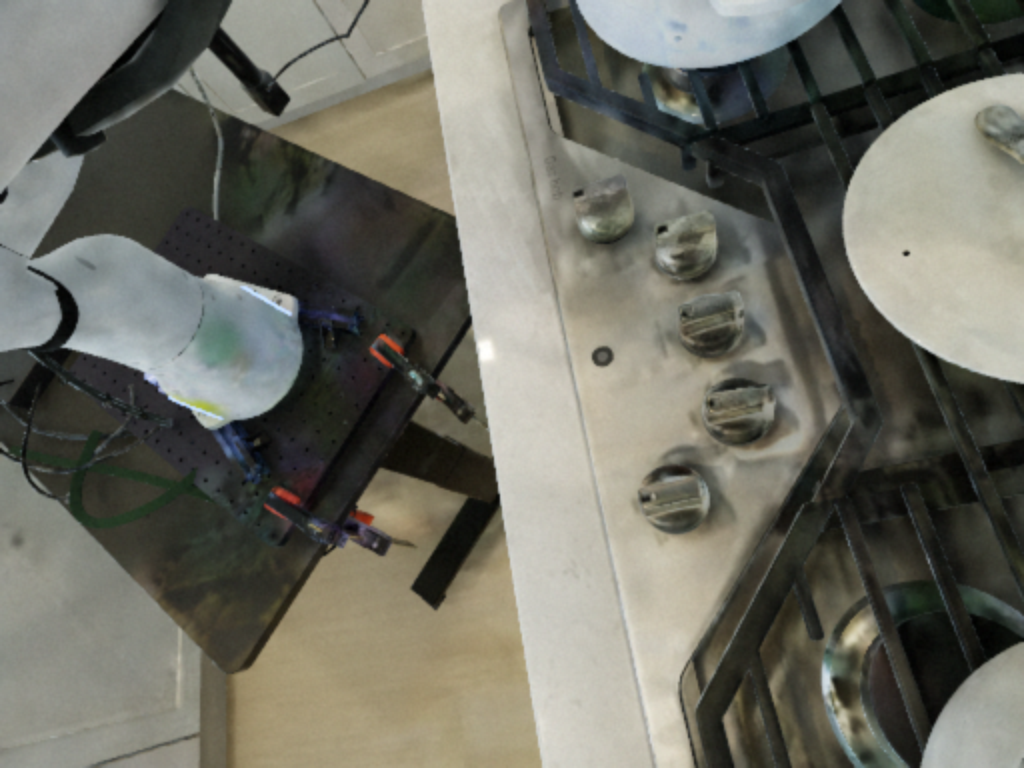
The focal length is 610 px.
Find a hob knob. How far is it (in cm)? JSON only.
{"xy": [707, 323], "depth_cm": 40.4}
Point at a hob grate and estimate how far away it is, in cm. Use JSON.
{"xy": [887, 503], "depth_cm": 35.9}
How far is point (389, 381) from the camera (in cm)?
73.8
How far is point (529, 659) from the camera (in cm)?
41.3
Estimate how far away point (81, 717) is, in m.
1.10
